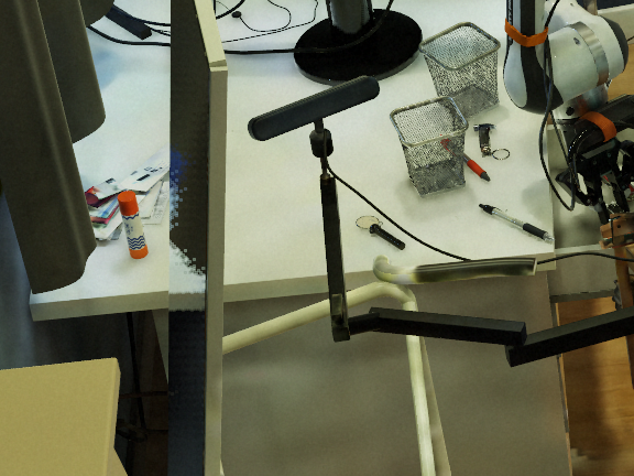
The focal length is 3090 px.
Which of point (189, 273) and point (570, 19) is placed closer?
point (189, 273)

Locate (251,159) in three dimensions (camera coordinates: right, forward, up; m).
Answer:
(-0.097, 4.594, 0.117)

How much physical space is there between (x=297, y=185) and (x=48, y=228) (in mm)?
520

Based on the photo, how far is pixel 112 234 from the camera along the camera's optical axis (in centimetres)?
448.2

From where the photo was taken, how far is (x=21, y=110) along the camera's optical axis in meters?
3.999

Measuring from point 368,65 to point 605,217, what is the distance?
462mm

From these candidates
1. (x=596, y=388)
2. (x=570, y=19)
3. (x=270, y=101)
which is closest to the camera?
(x=570, y=19)

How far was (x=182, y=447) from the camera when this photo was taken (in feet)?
12.268

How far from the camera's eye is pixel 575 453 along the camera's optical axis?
5.077 metres

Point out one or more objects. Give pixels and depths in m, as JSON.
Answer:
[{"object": "small mesh bin", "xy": [439, 171], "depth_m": 4.496}, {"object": "flat white packet", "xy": [156, 215], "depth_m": 4.510}, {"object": "black cables", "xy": [126, 21], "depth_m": 4.922}]

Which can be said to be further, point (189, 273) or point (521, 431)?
point (521, 431)

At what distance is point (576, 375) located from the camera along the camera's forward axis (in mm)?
5236

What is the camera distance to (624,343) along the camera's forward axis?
528.5 centimetres

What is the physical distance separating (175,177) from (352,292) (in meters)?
0.320

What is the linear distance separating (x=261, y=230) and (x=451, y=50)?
0.422 m

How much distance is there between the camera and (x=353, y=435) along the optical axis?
4594 mm

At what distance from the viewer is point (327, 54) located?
15.604 ft

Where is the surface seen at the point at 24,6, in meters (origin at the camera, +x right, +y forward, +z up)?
(-0.375, 3.968, 0.297)
